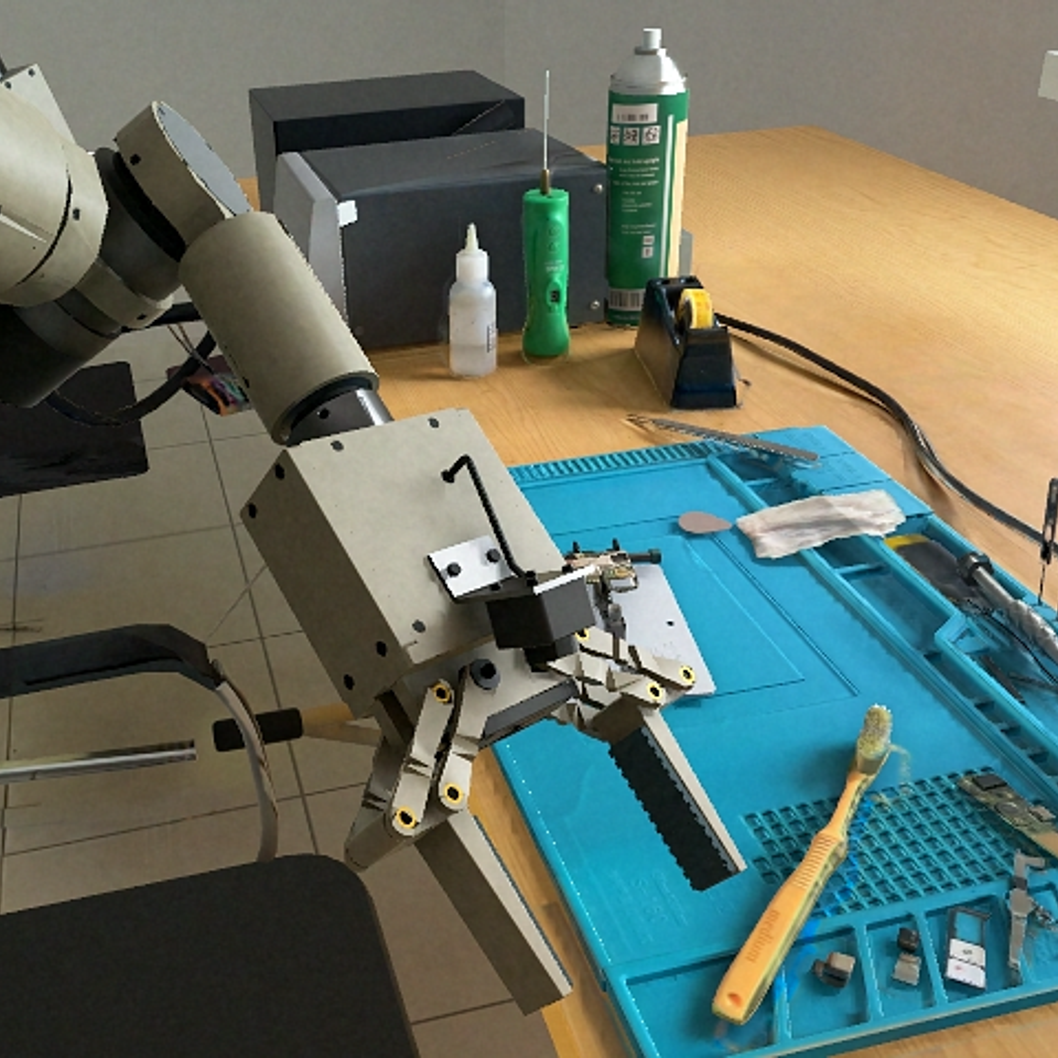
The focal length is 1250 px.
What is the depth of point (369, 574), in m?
0.381
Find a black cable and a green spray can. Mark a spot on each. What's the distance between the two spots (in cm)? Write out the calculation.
Black cable: pixel (796, 347), depth ≈ 96.0 cm
Green spray can: pixel (644, 117), depth ≈ 97.0 cm
Offset across the image ≈ 21.2 cm
Depth offset = 97.0 - 96.0 = 1.0 cm
Total distance = √(offset across the image² + depth offset²) = √(21.2² + 1.0²) = 21.2 cm
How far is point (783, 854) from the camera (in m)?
0.514
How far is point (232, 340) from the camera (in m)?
0.433
